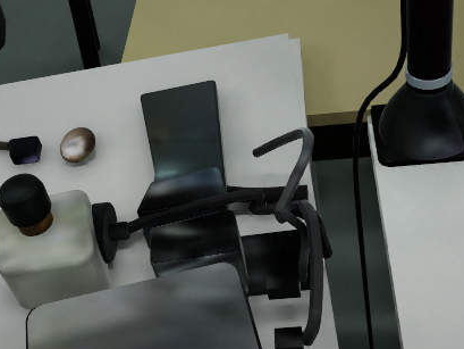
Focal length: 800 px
To pick up the shiny brown disc, how wide is it across? In centimetres, please. No need to be exact.
=> roughly 3 centimetres
The shiny brown disc near <85, 139> from the dark bent slab near <178, 125>, distance? In centimetres, please. No need to be exact.
=> roughly 8 centimetres
Distance of the black bar near <82, 10> from the lens? In centimetres, please. No need to be exact.
=> roughly 155 centimetres
